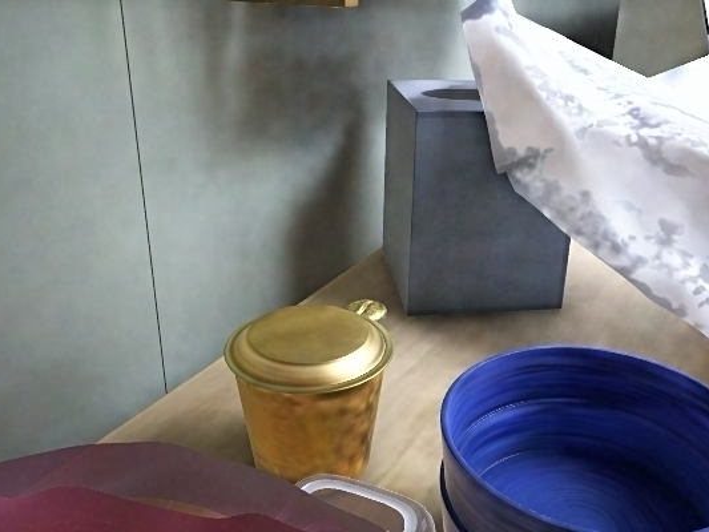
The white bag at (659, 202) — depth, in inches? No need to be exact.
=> 16
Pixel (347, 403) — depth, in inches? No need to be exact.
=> 12
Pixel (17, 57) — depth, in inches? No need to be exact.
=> 12
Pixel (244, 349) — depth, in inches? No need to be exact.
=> 13
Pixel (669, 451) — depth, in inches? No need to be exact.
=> 11
